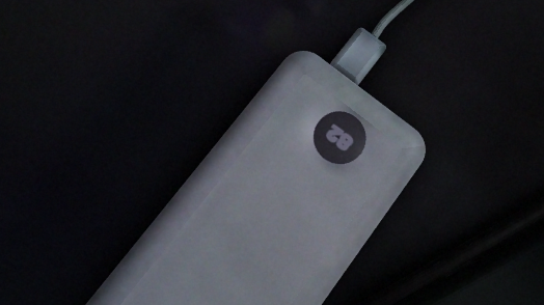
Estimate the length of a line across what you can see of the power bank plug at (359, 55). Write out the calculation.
Actual span ~ 1.4 cm
Endpoints: (344, 44), (372, 66)
Span in pixels = sqrt((372 - 344)**2 + (66 - 44)**2) = 36 px
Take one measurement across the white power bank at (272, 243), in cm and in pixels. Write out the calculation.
Actual span ~ 6.4 cm
Endpoints: (189, 176), (331, 291)
Span in pixels = sqrt((331 - 189)**2 + (291 - 176)**2) = 183 px
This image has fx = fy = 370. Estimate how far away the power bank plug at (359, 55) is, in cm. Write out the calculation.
Depth = focal length * actual span / span in pixels = 370 * 1.4 / 36 = 14.4 cm
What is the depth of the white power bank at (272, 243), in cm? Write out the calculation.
Depth = focal length * actual span / span in pixels = 370 * 6.4 / 183 = 12.9 cm
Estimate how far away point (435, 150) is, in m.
0.165
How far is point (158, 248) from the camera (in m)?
0.124
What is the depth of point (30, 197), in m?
0.154
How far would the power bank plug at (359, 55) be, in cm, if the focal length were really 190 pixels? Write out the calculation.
Depth = focal length * actual span / span in pixels = 190 * 1.4 / 36 = 7.4 cm
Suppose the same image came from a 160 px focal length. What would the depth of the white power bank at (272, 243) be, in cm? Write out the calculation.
Depth = focal length * actual span / span in pixels = 160 * 6.4 / 183 = 5.6 cm
